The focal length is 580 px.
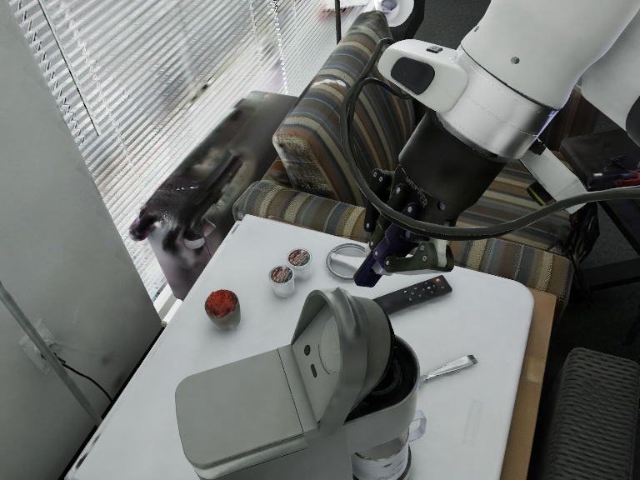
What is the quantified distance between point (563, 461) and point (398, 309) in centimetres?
35.2

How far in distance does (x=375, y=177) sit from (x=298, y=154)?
78.4 centimetres

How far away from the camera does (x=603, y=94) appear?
0.421m

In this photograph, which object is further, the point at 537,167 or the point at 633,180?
the point at 633,180

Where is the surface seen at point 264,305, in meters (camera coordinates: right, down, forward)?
(-0.104, 0.122, 1.076)

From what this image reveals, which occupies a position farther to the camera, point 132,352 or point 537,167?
point 132,352

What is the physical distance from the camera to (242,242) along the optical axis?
118.7cm

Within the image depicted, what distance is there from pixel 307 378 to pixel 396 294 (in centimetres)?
45.2

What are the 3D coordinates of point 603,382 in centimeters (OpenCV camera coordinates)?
(48.7, 24.4, 98.9)

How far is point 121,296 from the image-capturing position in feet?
5.048

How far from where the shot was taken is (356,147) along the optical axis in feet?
4.641

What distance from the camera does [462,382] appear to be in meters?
0.943

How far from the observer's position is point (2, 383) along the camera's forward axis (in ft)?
4.017

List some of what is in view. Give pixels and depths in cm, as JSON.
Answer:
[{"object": "silver spoon", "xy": [461, 361], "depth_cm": 96.2}, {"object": "black remote control", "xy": [432, 287], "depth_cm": 105.5}, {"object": "gray coffee machine", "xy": [276, 402], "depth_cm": 62.3}]

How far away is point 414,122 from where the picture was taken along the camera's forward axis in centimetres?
180.6

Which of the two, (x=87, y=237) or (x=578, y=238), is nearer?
(x=578, y=238)

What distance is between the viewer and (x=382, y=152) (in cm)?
153.9

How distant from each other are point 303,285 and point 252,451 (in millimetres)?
526
